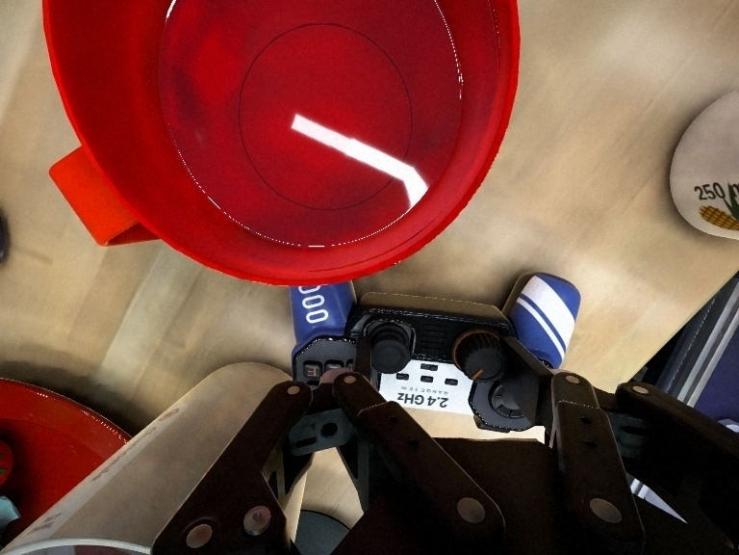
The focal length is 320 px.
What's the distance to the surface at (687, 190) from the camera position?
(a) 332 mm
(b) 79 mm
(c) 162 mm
c
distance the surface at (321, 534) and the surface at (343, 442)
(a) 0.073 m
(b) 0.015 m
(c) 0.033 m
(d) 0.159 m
d
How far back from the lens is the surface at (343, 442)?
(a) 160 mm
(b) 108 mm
b
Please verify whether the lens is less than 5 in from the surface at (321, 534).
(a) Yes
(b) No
b
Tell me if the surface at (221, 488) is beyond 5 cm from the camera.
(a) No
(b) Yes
b
